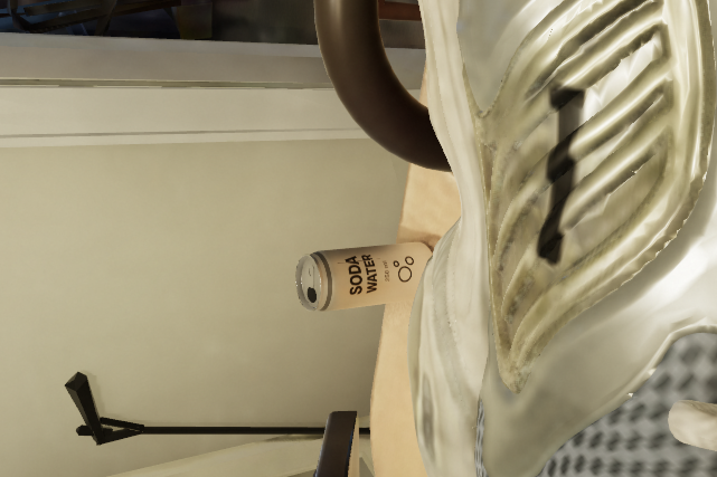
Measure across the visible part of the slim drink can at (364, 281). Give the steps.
True span: about 5.7 cm
Edges: (362, 247), (367, 305)
Span in pixels = sqrt((367 - 362)^2 + (305 - 247)^2) = 58 px
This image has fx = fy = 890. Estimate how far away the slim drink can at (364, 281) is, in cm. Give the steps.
Depth = focal length * true span / span in pixels = 890 * 5.7 / 58 = 87.5 cm
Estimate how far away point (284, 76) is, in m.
1.835
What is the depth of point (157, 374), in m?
2.011
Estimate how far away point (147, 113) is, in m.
1.645
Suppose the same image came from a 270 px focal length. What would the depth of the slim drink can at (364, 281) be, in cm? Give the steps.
Depth = focal length * true span / span in pixels = 270 * 5.7 / 58 = 26.5 cm
